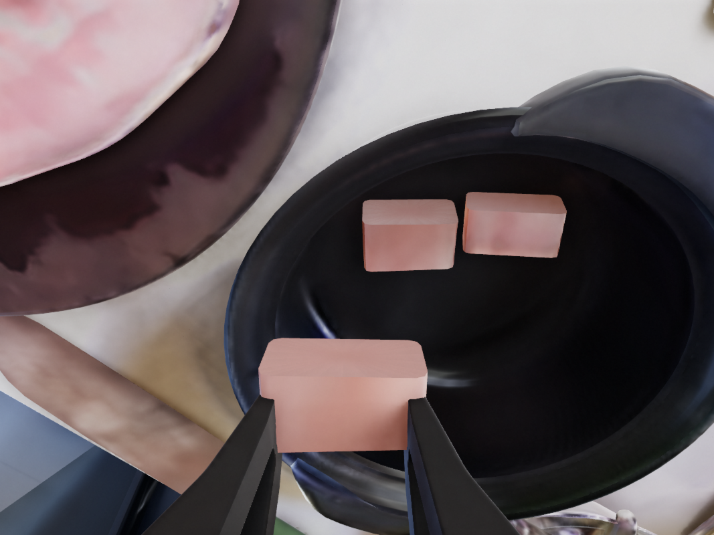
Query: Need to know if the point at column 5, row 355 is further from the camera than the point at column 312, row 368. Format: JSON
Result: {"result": true}
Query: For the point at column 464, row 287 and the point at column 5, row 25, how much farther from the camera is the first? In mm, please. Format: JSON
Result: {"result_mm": 106}
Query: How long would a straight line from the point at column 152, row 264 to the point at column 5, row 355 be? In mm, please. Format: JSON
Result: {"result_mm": 145}
